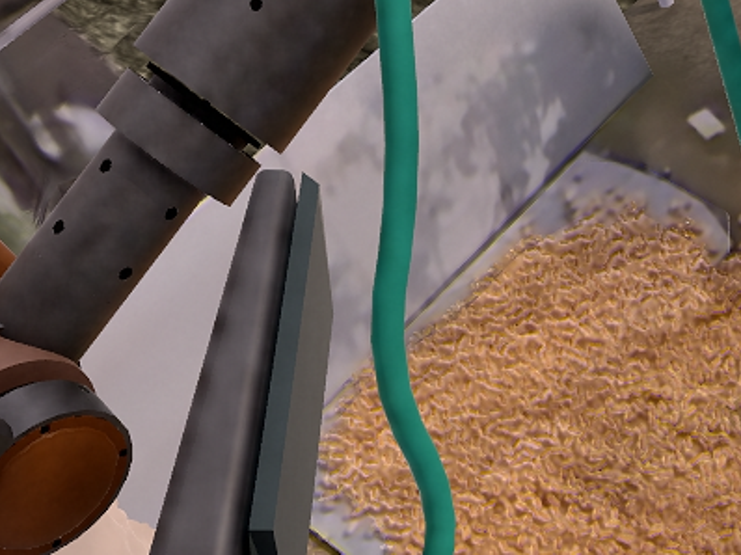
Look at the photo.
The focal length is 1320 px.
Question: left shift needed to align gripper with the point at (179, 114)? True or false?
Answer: True

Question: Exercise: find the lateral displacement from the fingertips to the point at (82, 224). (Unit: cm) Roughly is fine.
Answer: Left by 15 cm

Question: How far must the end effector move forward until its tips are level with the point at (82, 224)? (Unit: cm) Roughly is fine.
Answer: ~23 cm

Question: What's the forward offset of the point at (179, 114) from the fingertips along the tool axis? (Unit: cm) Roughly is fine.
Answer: ~25 cm

